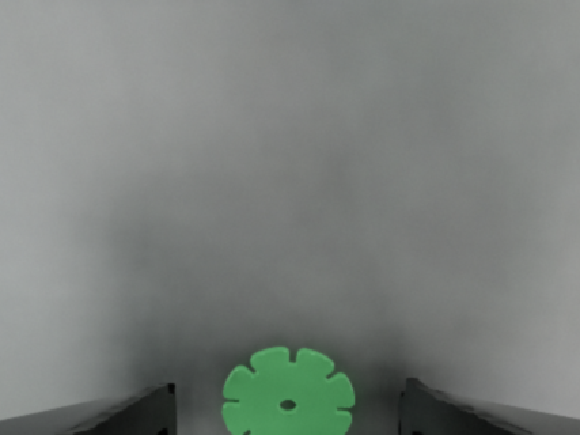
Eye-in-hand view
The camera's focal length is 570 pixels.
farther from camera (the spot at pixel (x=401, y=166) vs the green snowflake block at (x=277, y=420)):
the green snowflake block at (x=277, y=420)
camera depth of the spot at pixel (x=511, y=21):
112 millimetres
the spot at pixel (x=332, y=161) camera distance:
122 millimetres
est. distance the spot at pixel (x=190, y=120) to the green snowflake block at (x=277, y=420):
77 millimetres
